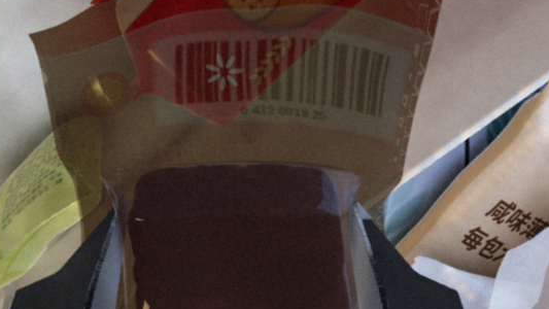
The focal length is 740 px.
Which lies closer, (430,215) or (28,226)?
(28,226)

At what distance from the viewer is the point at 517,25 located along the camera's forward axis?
6.92 inches

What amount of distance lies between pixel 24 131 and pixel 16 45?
0.032 metres

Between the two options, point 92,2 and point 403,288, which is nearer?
point 403,288

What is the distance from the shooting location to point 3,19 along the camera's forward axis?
0.769ft

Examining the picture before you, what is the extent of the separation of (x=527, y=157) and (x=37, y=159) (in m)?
0.162

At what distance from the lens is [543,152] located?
254 millimetres

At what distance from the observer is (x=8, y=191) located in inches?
9.25

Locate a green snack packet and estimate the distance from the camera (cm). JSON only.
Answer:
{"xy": [35, 201], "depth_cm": 21.5}

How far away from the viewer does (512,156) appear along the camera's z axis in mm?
254

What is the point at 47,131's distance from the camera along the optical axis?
0.256 m

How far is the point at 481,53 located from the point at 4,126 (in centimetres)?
16.2

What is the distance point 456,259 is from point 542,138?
0.055 m

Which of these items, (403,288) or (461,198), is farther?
(461,198)

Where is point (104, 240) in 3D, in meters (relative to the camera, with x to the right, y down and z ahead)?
(-0.029, 0.014, 0.124)

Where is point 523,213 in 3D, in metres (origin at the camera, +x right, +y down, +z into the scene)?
(0.089, 0.021, 0.270)

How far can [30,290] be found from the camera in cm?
10.9

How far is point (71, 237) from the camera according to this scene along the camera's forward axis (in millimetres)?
271

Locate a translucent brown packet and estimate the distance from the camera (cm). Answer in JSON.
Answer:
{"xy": [227, 163], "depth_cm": 13.1}
